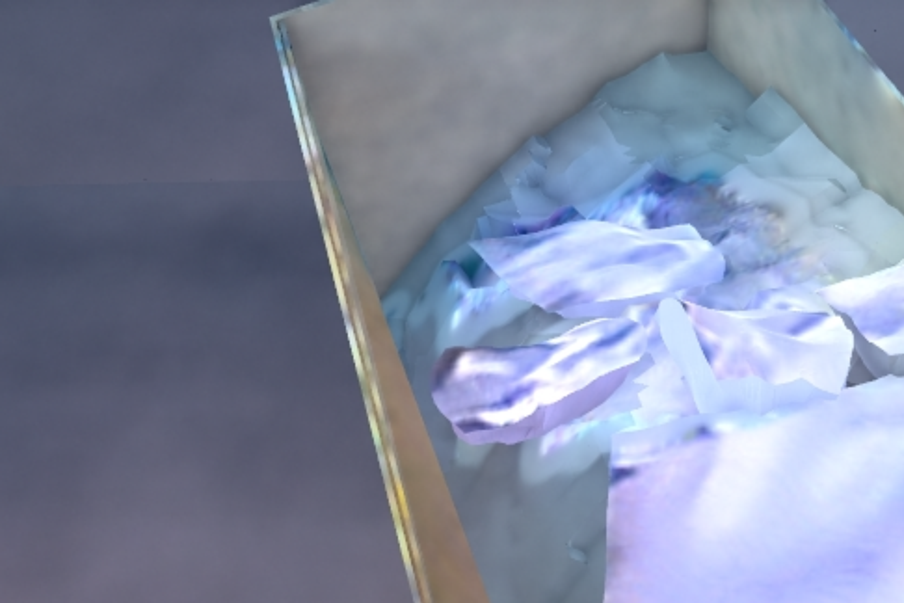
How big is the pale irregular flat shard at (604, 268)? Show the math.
True span ≈ 15.3 cm
Edges: (491, 268), (724, 268)
Span in pixels = 724 - 491 = 233 px
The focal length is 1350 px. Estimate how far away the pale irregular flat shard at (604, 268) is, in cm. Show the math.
Depth = focal length × true span / span in pixels = 1350 × 15.3 / 233 = 88.6 cm
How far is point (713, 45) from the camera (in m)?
1.00
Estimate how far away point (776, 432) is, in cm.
71.5
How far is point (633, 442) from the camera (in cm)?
73.6
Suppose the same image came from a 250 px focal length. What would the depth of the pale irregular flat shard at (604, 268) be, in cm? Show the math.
Depth = focal length × true span / span in pixels = 250 × 15.3 / 233 = 16.4 cm
